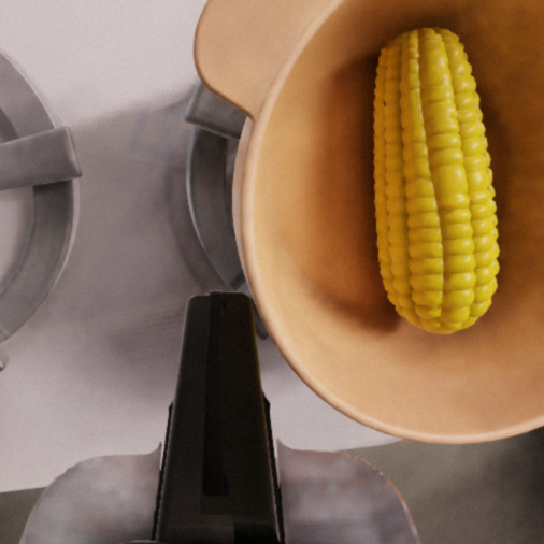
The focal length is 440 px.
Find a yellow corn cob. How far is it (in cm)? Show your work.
Location: (421, 134)
Edge pixels: (426, 28), (442, 334)
Size in the image = √((442 - 426)² + (334 - 28)²) = 306 px
True size ≈ 8.4 cm
Distance from the camera = focal length × true size / size in the image = 440 × 8.4 / 306 = 12.1 cm
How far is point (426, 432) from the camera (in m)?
0.106
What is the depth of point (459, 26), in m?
0.127
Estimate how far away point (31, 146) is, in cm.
13.5
